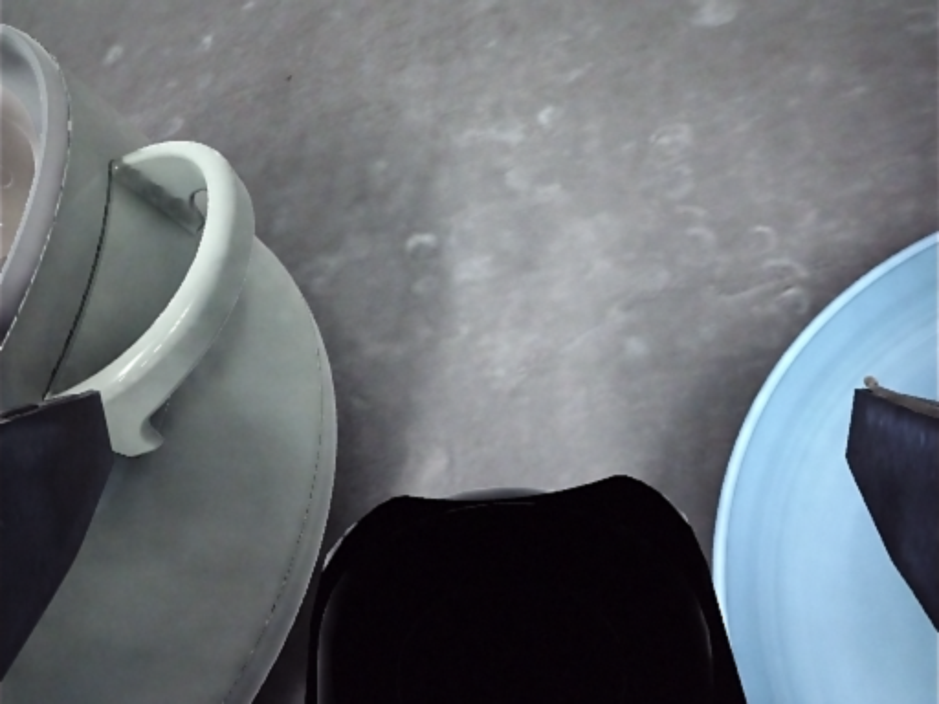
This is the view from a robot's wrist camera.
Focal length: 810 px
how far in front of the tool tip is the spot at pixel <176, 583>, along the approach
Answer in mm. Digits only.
65

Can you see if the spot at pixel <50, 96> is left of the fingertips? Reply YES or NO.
YES

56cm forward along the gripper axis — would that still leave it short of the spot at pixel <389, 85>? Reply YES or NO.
NO

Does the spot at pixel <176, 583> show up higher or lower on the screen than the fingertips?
lower

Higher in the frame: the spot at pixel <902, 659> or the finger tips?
the finger tips

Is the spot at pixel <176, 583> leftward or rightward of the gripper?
left

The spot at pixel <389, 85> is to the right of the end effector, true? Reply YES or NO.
NO

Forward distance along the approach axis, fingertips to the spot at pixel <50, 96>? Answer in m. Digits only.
0.101

